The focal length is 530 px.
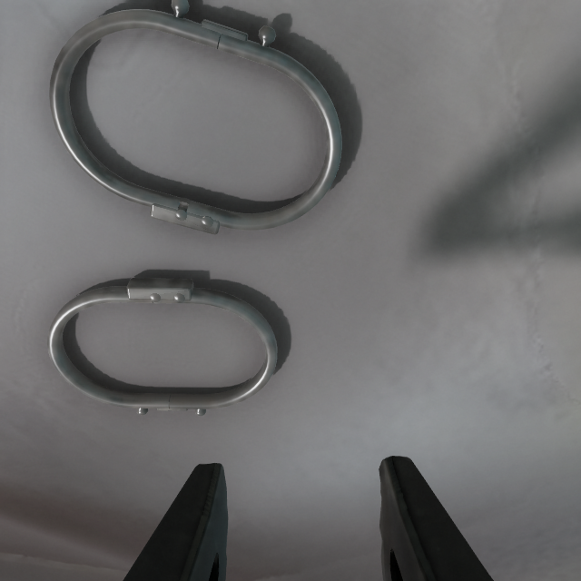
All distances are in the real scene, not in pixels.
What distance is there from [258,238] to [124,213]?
32mm

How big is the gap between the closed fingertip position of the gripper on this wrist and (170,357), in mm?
63

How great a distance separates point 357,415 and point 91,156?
0.104 metres

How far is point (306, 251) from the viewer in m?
0.132

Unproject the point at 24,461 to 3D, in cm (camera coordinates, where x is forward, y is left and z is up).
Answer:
(17.0, 8.5, -5.5)

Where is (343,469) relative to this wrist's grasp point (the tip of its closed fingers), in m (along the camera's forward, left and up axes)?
(0.075, -0.015, -0.024)

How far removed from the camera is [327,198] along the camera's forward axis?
12.5 centimetres

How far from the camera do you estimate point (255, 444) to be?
0.168 meters

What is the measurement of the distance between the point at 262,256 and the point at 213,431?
6.4cm

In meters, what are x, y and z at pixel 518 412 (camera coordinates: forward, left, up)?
(0.164, -0.071, -0.038)

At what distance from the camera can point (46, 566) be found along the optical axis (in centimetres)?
20.4

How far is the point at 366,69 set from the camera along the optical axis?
0.109 m

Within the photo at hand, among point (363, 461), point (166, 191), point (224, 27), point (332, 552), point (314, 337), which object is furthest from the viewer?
point (332, 552)

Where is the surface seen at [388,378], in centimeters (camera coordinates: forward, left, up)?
(15.5, -2.9, -2.6)

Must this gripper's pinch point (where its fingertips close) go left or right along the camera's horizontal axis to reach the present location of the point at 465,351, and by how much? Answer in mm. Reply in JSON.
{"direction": "right", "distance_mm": 48}

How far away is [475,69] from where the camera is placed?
110mm

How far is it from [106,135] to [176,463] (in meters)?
0.106

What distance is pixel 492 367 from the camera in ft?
0.506

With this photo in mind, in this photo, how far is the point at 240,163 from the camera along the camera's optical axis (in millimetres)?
119

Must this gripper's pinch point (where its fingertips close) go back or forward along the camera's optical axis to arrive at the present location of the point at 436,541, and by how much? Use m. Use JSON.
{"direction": "back", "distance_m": 0.026}

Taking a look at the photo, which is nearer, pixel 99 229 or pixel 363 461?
pixel 99 229

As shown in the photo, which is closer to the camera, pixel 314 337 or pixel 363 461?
pixel 314 337

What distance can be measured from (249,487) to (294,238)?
0.311ft

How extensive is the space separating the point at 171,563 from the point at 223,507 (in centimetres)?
2.7

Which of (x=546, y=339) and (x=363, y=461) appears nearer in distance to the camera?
(x=546, y=339)

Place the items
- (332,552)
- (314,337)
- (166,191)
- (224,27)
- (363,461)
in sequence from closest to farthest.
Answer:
(224,27), (166,191), (314,337), (363,461), (332,552)

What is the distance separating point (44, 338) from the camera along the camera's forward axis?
0.144 metres
